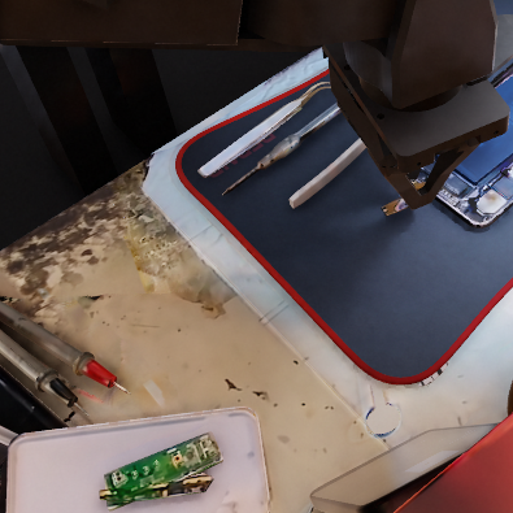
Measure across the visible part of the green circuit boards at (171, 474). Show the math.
Physical size ≈ 6.5 cm
Edges: (106, 501), (222, 455)
Apparent size = √((222 - 106)² + (501 - 455)²) = 125 px
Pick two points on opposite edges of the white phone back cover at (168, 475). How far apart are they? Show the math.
Physical size ≈ 13.7 cm
Edges: (6, 497), (264, 462)
Apparent size = √((264 - 6)² + (497 - 462)²) = 260 px
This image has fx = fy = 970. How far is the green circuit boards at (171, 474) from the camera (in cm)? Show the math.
Depth = focal length × physical size / apparent size = 970 × 6.5 / 125 = 50.4 cm
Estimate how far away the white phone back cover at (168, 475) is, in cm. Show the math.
Depth = focal length × physical size / apparent size = 970 × 13.7 / 260 = 51.1 cm
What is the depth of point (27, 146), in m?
1.277
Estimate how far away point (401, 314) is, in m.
0.579
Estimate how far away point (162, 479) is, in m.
0.522
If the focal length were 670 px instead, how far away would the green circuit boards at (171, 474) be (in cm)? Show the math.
Depth = focal length × physical size / apparent size = 670 × 6.5 / 125 = 34.8 cm
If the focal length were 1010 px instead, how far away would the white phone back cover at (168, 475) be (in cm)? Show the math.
Depth = focal length × physical size / apparent size = 1010 × 13.7 / 260 = 53.2 cm
